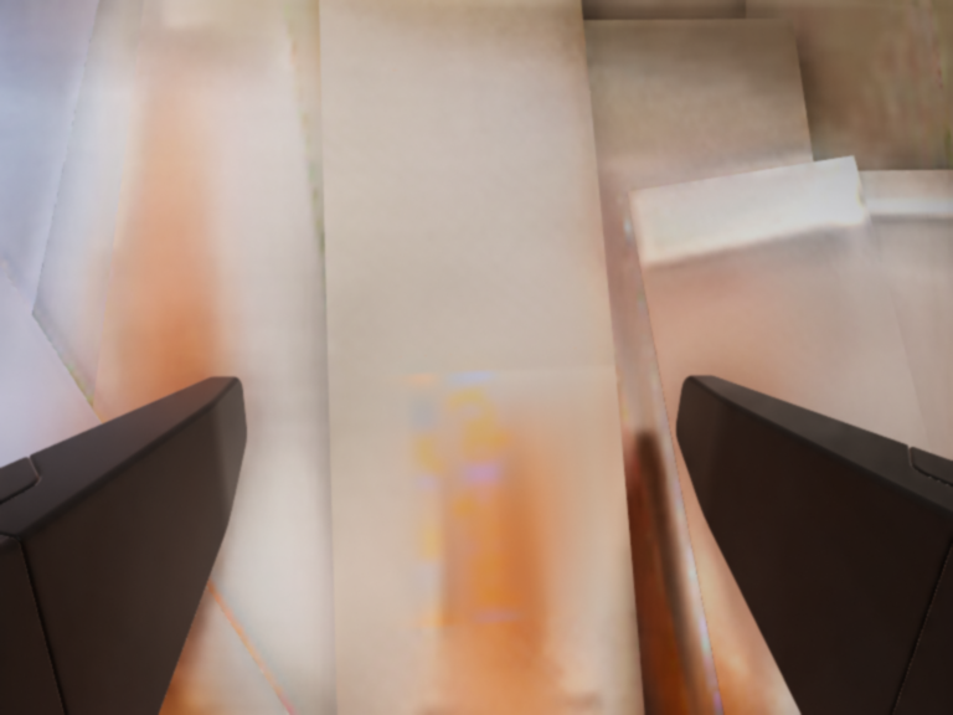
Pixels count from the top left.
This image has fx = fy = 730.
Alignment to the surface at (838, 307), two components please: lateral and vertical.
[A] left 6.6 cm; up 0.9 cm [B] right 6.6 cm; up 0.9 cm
[B] right 6.6 cm; up 0.9 cm
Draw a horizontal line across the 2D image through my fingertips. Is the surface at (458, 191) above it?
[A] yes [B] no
[A] yes
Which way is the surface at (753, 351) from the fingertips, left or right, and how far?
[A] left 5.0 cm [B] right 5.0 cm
[B] right 5.0 cm
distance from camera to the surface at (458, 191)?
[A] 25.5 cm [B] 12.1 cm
[B] 12.1 cm
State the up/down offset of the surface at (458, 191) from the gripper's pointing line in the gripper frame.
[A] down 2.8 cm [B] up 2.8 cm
[B] up 2.8 cm
